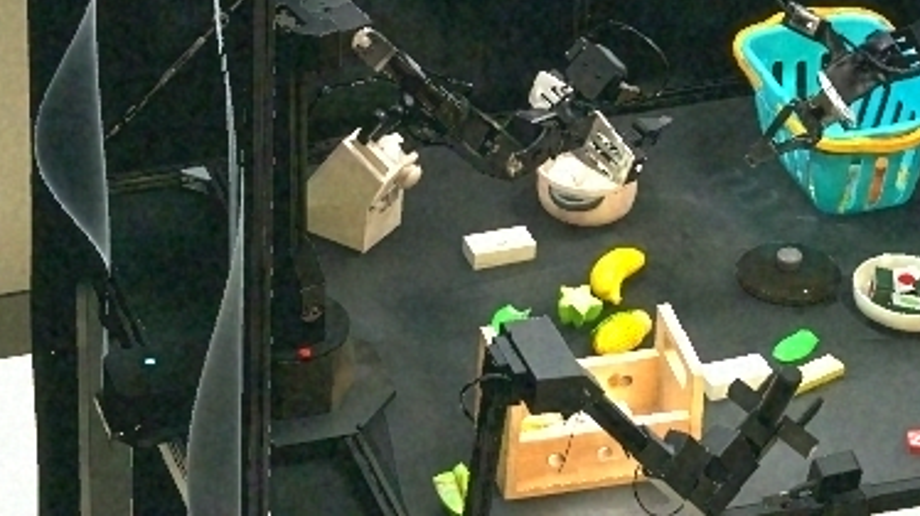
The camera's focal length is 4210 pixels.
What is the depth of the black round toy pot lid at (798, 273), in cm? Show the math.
Physical size: about 11.3 cm
Opposite edges: (736, 273), (840, 273)
Apparent size = 840 - 736 = 104 px
Distance = focal length * physical size / apparent size = 4210 * 11.3 / 104 = 457.4 cm
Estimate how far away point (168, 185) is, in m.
4.665
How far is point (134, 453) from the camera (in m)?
4.896
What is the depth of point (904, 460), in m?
4.300
